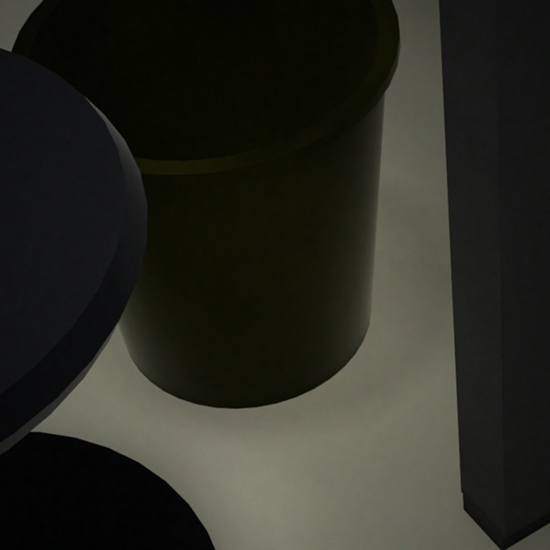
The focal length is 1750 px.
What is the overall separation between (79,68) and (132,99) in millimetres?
75

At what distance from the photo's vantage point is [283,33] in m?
1.47

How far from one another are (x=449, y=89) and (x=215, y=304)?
1.161 feet

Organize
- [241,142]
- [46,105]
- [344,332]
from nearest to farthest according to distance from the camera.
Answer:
[46,105] < [344,332] < [241,142]

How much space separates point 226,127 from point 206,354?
236 mm

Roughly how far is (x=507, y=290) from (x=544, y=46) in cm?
18.7

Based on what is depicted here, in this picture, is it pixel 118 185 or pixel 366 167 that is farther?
pixel 366 167

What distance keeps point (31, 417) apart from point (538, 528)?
0.56 m

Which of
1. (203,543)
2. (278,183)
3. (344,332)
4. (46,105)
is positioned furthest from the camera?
(344,332)

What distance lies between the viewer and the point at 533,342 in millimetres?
1194

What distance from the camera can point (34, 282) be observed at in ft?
3.17

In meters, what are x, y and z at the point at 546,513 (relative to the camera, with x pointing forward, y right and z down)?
(1.340, 0.207, 0.182)

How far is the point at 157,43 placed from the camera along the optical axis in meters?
1.48

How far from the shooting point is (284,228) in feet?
4.29

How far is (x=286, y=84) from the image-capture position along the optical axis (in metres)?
1.51

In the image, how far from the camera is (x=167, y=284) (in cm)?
135.3

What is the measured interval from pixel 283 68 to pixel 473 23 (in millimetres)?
500

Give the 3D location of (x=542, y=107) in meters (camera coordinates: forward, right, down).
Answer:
(1.052, 0.160, -0.100)

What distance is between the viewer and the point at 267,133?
1.55 m

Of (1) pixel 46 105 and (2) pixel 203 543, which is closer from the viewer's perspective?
(1) pixel 46 105

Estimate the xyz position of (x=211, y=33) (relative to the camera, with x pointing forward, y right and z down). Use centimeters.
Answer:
(148.7, -5.4, -20.5)

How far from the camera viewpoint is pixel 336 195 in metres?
1.32
